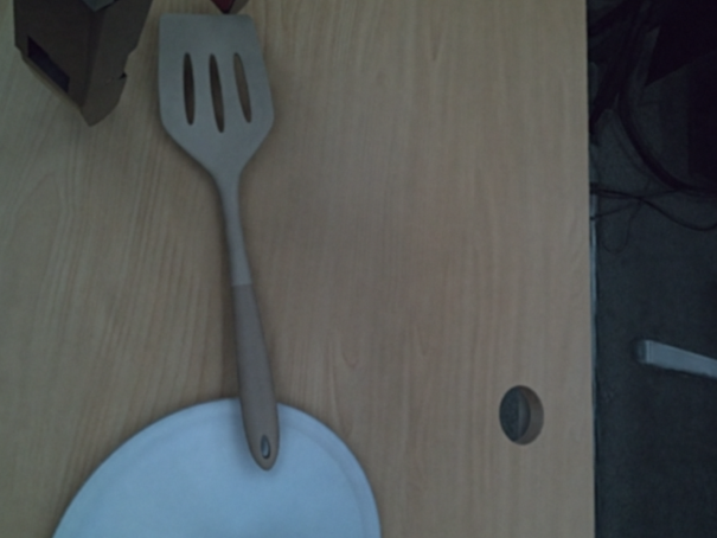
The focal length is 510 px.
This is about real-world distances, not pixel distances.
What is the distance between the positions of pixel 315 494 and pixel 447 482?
11.5 centimetres

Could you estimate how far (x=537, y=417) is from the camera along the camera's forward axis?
0.46 metres

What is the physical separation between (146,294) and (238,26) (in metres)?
0.20

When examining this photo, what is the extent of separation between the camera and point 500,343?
44.6cm

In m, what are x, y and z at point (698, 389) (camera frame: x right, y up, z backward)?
(0.994, -0.352, -1.466)

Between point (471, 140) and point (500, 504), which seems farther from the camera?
point (471, 140)

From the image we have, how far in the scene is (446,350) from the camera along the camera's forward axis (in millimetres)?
422

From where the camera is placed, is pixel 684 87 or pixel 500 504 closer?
pixel 500 504

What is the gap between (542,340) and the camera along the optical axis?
46.6 cm

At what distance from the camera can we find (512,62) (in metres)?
0.52

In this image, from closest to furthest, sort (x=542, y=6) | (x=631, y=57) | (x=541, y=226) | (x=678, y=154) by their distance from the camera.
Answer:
1. (x=541, y=226)
2. (x=542, y=6)
3. (x=631, y=57)
4. (x=678, y=154)

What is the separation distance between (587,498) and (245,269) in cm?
36.8

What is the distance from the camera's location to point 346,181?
413 mm

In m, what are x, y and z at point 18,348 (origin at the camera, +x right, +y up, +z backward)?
(-0.201, -0.047, -0.300)

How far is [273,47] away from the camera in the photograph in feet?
1.34

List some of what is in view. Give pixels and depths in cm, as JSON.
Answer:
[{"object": "beige slotted spatula", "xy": [238, 36], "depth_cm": 35.9}]

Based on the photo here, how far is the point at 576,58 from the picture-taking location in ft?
1.84

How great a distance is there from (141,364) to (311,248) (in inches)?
5.65
